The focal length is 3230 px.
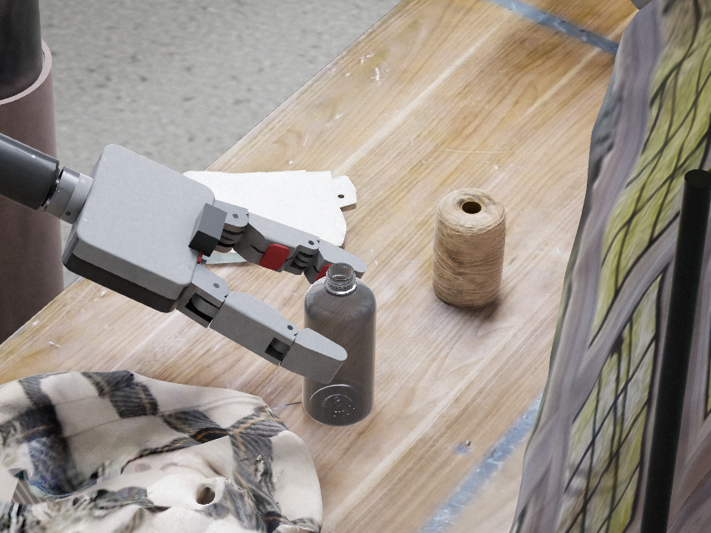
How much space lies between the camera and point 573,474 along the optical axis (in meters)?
2.333

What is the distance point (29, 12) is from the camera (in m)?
3.401

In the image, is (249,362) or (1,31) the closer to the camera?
(249,362)

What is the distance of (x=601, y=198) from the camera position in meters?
2.045

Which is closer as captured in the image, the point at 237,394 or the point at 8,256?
the point at 237,394

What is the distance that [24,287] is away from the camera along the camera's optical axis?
3.606 m

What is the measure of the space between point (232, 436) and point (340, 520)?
12.6 cm

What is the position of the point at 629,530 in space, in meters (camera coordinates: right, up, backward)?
(0.218, -0.210, -2.566)

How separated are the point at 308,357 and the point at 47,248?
751 mm

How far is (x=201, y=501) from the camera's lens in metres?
2.913

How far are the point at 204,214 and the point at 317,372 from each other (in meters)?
0.177

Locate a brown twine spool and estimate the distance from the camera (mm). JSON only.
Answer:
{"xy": [454, 281], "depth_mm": 3137}

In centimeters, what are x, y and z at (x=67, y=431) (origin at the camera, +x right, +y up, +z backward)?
(-26.6, -15.3, -299.1)

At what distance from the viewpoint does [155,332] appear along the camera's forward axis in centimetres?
312.5

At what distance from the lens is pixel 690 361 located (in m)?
2.528

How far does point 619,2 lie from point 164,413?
2.719 feet

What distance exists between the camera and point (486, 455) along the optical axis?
3005mm

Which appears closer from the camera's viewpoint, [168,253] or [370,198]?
[168,253]
